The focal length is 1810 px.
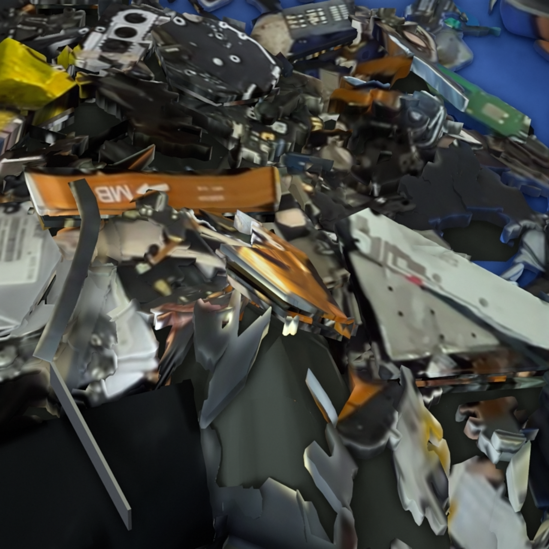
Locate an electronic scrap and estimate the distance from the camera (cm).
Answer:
[389,84], 59.2 cm

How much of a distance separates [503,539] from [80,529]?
0.418ft

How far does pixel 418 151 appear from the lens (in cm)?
58.5

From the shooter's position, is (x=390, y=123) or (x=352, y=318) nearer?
(x=352, y=318)

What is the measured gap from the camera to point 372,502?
1.644 ft

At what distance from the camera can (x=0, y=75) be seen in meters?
0.569

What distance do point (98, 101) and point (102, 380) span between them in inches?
4.81

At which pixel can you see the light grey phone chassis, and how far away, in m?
(437, 339), 0.520 m

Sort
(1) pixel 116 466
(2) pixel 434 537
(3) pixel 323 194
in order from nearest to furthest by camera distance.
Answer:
1. (1) pixel 116 466
2. (2) pixel 434 537
3. (3) pixel 323 194

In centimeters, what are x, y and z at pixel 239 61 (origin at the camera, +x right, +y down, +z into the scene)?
(-1.1, -7.0, 59.7)

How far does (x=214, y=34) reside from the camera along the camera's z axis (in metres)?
0.602

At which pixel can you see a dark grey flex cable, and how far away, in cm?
(80, 189), 50.3 cm

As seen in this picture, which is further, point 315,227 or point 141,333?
point 315,227

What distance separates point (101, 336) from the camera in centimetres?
48.5

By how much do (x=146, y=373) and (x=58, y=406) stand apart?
2.5cm

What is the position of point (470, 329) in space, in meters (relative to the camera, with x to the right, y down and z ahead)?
(0.057, 0.016, 0.527)

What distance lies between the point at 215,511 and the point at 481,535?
8.8 centimetres

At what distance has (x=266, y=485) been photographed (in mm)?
479

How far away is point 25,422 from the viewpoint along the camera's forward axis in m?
0.475

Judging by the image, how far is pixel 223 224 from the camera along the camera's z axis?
1.718 feet
